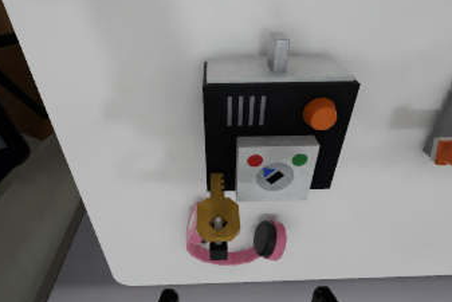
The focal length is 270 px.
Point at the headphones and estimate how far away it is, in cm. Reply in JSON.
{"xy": [267, 230], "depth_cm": 31.8}
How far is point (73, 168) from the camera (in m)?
0.30
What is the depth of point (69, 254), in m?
0.51
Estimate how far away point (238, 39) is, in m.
0.23
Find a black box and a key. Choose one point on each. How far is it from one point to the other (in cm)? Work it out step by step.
Black box: pixel (255, 144), depth ≈ 20.1 cm
Key: pixel (232, 224), depth ≈ 17.2 cm
Offset in the image plane ≈ 5.3 cm
Depth offset = 20.1 − 17.2 = 2.9 cm
Total distance = √(offset in the image plane² + depth offset²) = √(5.3² + 2.9²) = 6.0 cm
